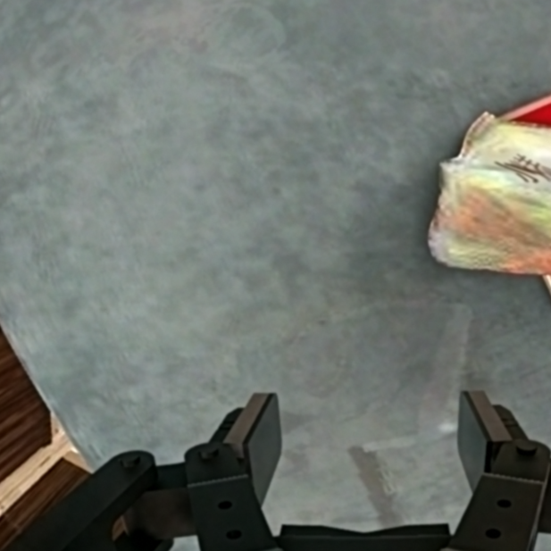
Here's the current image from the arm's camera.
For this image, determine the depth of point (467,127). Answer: about 322 mm
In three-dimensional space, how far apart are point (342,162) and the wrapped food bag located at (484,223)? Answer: about 110 mm
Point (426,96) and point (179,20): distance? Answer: about 198 mm
